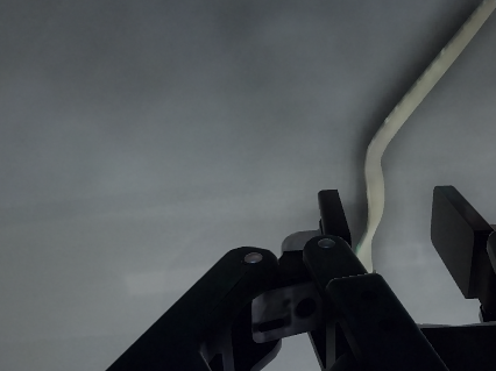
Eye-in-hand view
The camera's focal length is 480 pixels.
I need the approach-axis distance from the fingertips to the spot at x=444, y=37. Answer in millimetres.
25 millimetres
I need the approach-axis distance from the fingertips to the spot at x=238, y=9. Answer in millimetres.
26 millimetres
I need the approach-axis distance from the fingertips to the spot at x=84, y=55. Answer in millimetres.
26 millimetres
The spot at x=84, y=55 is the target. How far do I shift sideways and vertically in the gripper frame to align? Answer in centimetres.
left 10.8 centimetres and up 5.1 centimetres
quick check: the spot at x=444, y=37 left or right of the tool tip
right
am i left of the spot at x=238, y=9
no
